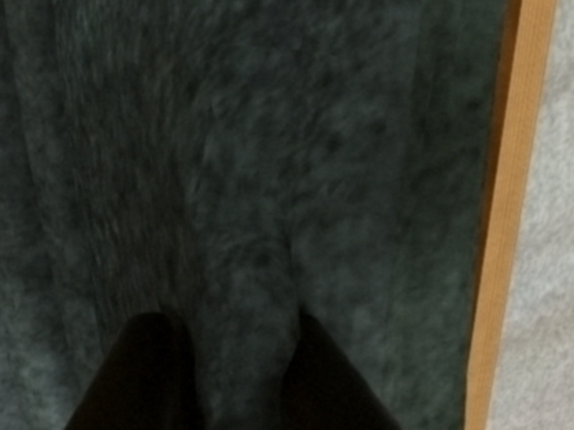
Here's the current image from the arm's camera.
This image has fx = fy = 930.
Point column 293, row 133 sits 77 mm from the camera.
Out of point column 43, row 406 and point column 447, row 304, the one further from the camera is point column 43, row 406.
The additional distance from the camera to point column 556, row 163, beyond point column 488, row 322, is 33 mm.
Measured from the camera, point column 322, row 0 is 75 mm away.
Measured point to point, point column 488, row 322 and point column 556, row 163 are 52 mm apart.
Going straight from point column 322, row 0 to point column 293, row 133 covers 11 mm.
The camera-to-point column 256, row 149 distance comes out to 77 mm.
